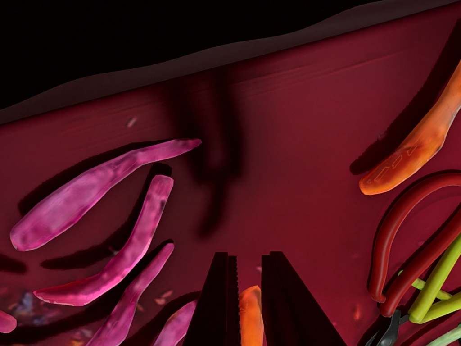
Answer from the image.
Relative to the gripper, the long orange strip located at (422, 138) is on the right.
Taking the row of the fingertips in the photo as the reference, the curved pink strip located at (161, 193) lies above it.
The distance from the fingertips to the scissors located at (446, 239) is 143 mm.
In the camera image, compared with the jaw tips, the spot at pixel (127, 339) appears lower.
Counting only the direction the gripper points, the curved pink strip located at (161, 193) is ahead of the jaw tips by 39 mm.
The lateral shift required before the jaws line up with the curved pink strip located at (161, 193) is 38 mm to the left.
